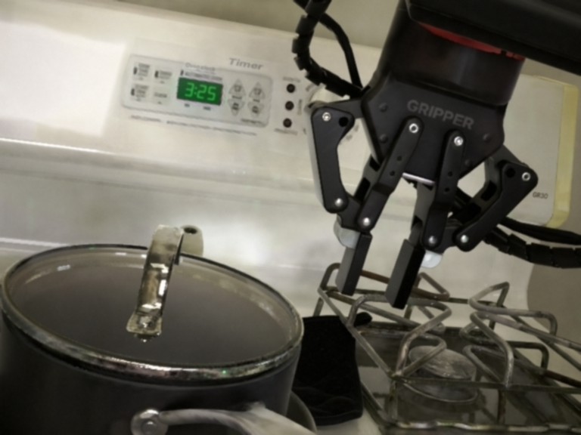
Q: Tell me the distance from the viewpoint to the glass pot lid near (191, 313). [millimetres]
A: 493
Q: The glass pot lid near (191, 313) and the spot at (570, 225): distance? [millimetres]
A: 968
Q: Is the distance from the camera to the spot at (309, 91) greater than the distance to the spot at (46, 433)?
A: Yes
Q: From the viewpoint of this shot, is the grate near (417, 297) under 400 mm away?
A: No
